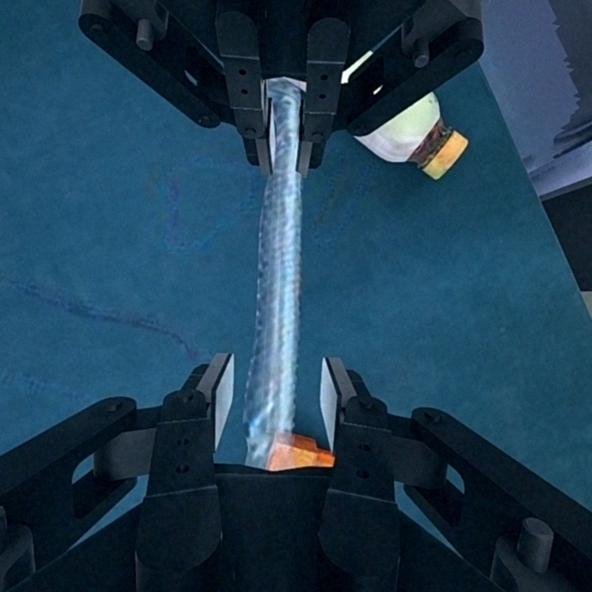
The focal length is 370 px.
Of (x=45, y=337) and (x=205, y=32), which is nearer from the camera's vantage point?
(x=205, y=32)

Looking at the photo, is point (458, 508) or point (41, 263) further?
point (41, 263)

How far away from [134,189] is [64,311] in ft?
0.436

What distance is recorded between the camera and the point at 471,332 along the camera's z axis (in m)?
0.357

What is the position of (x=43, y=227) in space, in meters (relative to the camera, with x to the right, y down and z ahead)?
(-0.237, -0.064, 0.343)

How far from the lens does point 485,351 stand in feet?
1.172

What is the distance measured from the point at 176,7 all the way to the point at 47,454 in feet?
0.405

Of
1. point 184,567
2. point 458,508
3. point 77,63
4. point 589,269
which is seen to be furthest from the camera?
point 589,269

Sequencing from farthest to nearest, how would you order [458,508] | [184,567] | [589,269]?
1. [589,269]
2. [458,508]
3. [184,567]

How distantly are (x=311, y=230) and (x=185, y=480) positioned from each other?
0.986 ft

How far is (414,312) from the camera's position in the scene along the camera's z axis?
35.5 cm

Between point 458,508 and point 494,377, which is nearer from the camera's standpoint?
point 458,508

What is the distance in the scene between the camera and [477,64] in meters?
0.354

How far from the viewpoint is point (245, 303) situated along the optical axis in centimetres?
34.9

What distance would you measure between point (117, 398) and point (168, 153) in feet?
0.987

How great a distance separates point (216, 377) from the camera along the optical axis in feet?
0.416

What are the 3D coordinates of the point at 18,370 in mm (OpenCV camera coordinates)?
(-259, 69, 343)

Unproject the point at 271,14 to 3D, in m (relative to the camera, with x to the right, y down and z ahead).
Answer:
(-0.007, -0.083, 0.107)

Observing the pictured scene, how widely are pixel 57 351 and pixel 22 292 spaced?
0.209 feet

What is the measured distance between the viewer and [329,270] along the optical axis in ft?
1.153

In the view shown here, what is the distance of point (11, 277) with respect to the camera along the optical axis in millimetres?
342

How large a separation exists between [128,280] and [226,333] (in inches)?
4.16

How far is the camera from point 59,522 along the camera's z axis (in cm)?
8.3
